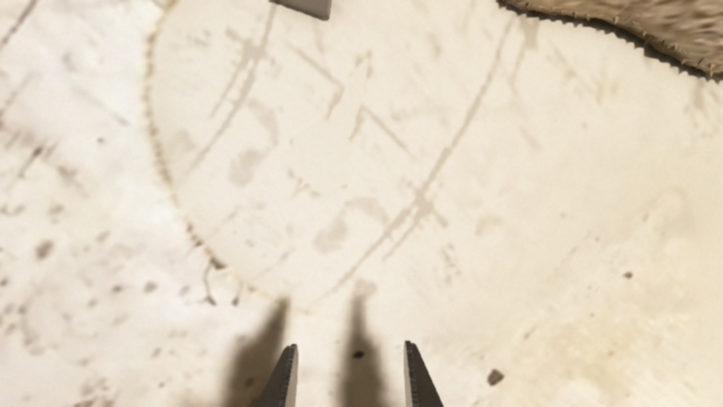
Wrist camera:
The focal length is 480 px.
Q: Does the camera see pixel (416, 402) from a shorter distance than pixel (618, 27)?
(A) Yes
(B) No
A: (A)
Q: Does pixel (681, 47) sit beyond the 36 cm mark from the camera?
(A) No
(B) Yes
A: (A)
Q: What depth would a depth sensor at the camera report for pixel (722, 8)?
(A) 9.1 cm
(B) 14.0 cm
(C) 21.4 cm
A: (B)
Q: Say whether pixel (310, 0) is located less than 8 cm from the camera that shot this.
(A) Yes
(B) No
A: (B)
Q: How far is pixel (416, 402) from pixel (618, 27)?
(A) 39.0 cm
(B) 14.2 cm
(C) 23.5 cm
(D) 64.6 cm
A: (B)
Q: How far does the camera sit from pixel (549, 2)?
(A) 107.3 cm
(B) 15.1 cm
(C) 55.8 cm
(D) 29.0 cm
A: (B)
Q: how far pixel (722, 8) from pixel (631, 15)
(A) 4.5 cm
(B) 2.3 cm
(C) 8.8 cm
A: (B)
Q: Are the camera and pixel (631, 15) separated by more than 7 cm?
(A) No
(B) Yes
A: (B)
